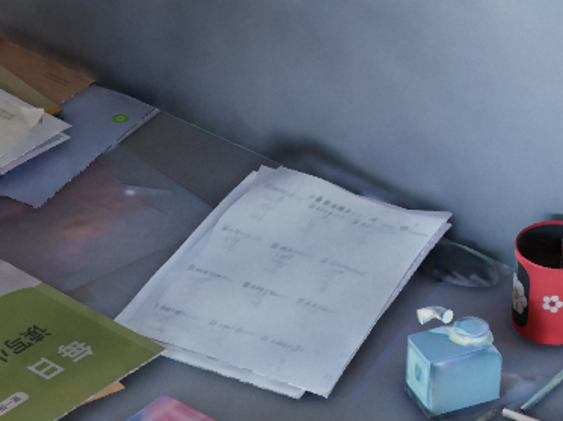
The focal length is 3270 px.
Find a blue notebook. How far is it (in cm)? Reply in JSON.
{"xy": [59, 162], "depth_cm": 339.1}
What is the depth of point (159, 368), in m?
3.11
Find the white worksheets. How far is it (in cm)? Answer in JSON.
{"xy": [231, 196], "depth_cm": 332.1}
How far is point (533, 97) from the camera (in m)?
3.16
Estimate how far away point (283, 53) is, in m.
3.34
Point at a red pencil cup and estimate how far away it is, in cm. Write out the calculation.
Pixel: (557, 293)
Opposite edges: (553, 343), (559, 220)
Span in the image = √((559 − 553)² + (343 − 220)²) = 123 px
True span ≈ 12.2 cm
Distance = focal length × true span / span in the image = 3270 × 12.2 / 123 = 324.3 cm
